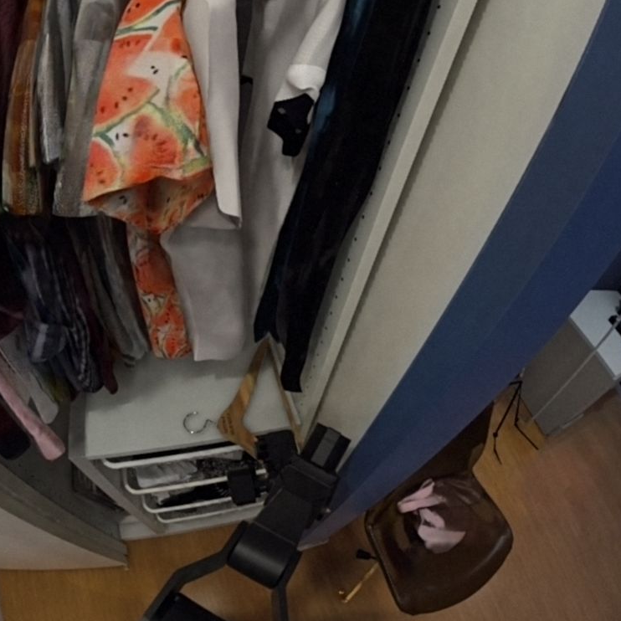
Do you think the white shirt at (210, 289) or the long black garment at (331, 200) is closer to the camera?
The long black garment.
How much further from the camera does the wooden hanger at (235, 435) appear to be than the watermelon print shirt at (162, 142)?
14.5 inches.
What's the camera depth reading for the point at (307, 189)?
15.9 inches.
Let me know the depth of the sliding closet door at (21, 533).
19.1 inches.
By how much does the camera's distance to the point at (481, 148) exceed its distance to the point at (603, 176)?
3.7 inches.
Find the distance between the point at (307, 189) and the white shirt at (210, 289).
8.6 inches.
